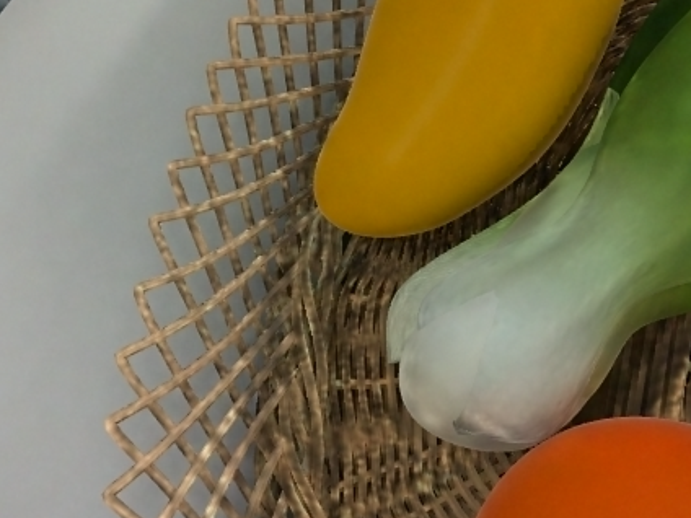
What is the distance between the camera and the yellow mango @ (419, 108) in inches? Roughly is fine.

8

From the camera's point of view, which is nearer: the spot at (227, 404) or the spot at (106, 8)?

spot at (227, 404)

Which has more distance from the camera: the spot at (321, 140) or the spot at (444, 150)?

spot at (321, 140)

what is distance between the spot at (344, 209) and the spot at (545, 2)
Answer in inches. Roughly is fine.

3

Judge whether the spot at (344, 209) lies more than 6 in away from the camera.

yes

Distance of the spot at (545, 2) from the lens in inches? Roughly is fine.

8

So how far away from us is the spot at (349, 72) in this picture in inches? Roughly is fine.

11

